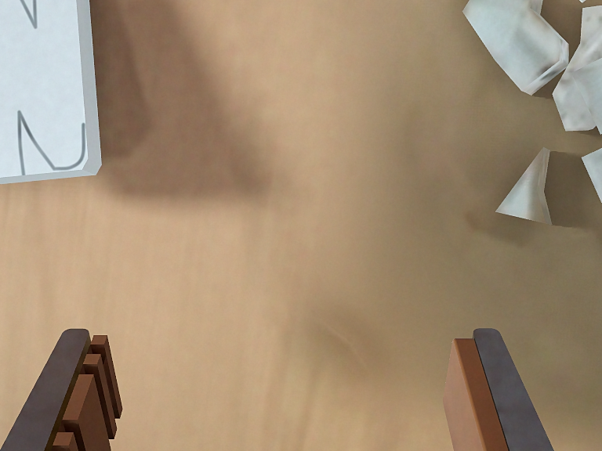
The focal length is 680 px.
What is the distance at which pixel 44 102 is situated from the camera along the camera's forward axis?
0.644 ft

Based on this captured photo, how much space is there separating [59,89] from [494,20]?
12.9cm

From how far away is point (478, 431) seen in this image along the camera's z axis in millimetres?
87

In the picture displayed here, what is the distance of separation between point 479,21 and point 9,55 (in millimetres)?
138

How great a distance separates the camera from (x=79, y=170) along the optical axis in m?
0.196

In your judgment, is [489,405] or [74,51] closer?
[489,405]

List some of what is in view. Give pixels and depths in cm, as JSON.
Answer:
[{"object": "pointed foam offcut", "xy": [526, 200], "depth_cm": 21.1}]

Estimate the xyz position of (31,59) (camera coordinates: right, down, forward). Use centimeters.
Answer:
(-7.8, -4.8, 19.7)

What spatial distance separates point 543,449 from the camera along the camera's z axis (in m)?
0.084

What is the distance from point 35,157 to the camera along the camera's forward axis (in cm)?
19.5

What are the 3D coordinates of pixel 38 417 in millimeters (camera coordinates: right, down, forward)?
(-34, 25, 88)

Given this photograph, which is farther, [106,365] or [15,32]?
[15,32]

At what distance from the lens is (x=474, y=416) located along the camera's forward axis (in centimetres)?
8.9

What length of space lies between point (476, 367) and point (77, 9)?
15.9 centimetres

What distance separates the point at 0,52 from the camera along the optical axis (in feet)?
0.648

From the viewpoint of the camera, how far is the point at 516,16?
201 millimetres

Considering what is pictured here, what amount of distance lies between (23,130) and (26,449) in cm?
13.3
